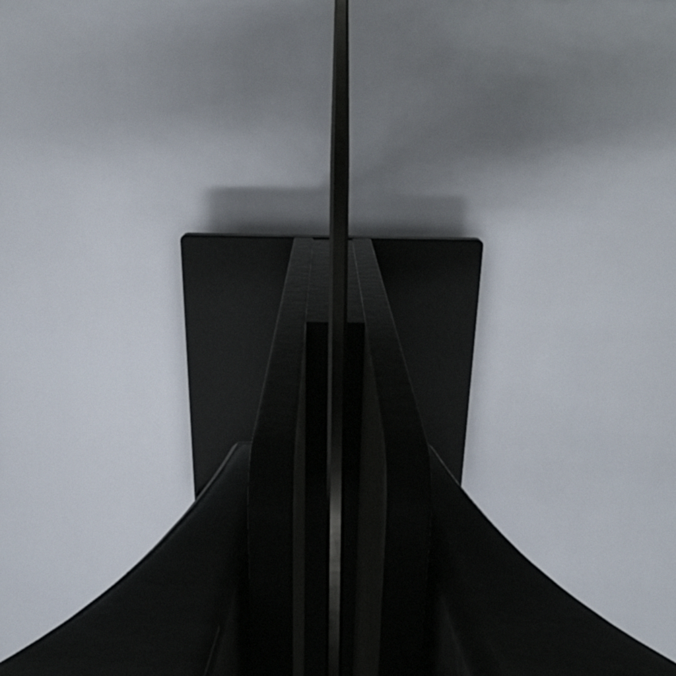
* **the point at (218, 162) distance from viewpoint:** 20.2 cm.
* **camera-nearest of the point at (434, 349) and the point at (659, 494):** The point at (434, 349).
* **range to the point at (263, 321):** 19.3 cm.
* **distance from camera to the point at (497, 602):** 7.6 cm.
